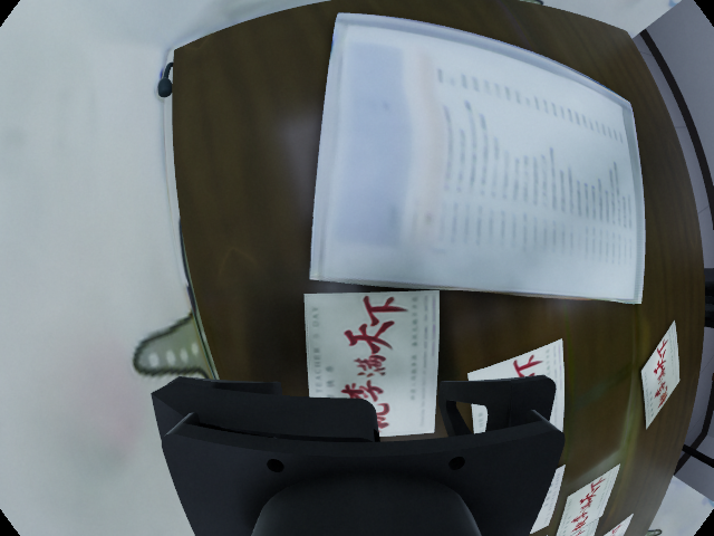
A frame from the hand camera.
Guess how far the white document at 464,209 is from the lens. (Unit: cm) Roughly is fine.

Around 19 centimeters.

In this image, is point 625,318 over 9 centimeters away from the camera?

yes

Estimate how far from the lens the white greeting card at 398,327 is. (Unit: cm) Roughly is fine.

Looks like 19 centimeters.

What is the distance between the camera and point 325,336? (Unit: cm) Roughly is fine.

Approximately 19 centimeters.

